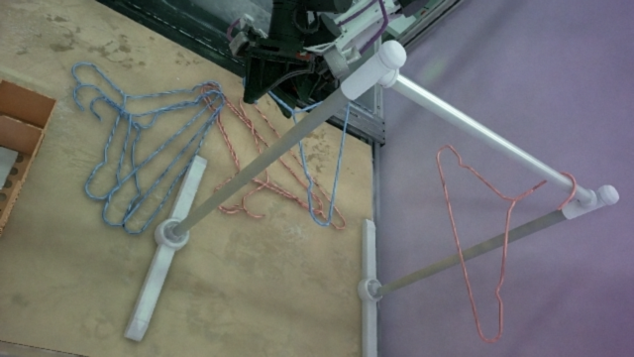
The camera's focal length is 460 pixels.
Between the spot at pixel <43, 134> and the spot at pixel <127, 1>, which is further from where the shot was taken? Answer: I'd go with the spot at pixel <127, 1>.
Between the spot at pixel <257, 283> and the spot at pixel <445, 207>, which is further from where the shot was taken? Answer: I'd go with the spot at pixel <445, 207>.
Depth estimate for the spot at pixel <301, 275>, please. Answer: Roughly 1021 millimeters from the viewpoint.
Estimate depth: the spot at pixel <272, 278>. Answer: 974 millimeters.
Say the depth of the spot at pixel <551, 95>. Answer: 970 millimeters.
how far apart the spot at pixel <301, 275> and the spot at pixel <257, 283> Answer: I get 116 millimeters.
